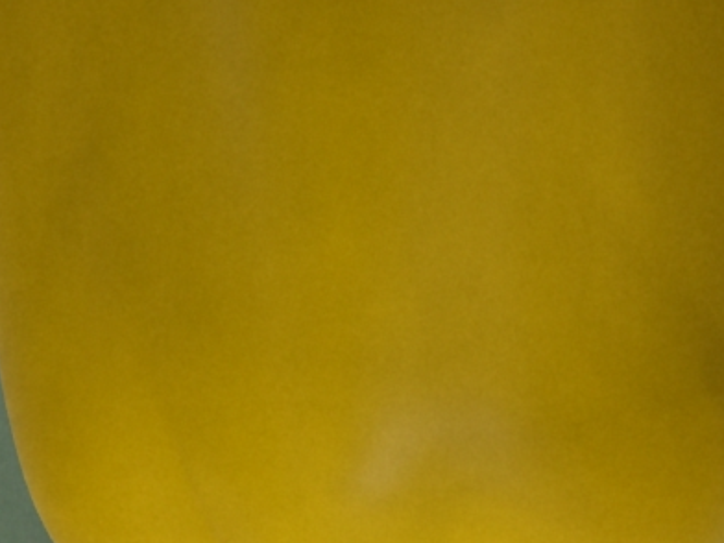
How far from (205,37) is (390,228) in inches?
0.69

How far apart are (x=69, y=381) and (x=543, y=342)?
35 millimetres

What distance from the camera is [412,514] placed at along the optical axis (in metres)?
0.074

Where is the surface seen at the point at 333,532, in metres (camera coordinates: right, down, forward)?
(-0.002, 0.017, 0.075)

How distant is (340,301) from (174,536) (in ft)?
0.079

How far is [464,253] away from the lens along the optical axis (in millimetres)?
72

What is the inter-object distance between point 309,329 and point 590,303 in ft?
0.059

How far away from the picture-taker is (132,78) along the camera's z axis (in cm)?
7.9

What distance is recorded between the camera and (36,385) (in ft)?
0.286

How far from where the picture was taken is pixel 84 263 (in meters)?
0.083

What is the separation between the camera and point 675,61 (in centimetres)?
7.6

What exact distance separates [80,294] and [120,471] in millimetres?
13

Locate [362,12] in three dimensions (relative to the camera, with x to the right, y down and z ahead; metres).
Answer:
(0.000, -0.016, 0.072)

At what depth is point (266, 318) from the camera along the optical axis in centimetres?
7.4

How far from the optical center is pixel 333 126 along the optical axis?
72 millimetres

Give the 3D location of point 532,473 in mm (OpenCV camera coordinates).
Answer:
(11, 13, 73)

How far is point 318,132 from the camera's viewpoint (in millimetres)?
72

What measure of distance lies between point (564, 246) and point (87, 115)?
3.5cm
